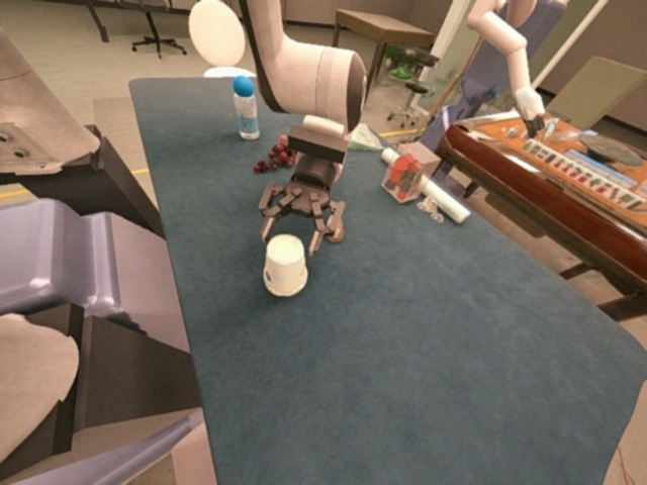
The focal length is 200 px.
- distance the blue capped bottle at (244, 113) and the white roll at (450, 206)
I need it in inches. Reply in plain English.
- Somewhere around 23.7 inches.
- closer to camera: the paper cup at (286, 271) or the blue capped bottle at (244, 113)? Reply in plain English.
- It's the paper cup.
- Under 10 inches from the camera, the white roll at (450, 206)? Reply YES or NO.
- NO
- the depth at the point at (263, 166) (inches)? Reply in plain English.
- Roughly 20.8 inches.
